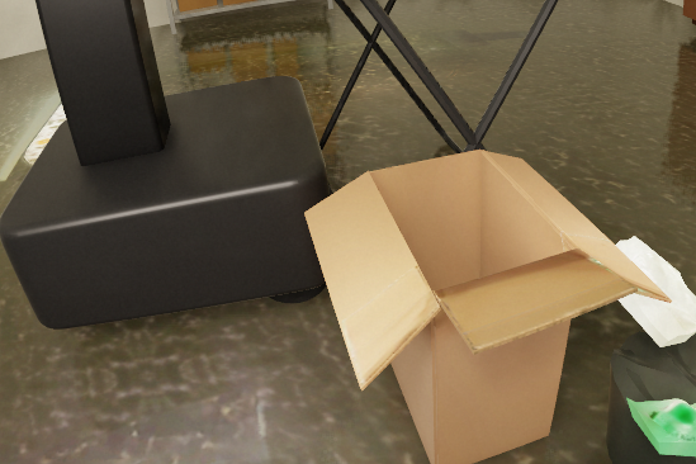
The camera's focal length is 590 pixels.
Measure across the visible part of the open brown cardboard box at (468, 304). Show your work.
Physical span: about 42.5 cm
Edge pixels: (345, 185), (557, 390)
Span in pixels = sqrt((557 - 345)^2 + (390 - 185)^2) = 295 px
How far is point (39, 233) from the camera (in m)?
0.903
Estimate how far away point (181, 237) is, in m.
0.961
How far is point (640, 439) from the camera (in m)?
0.674
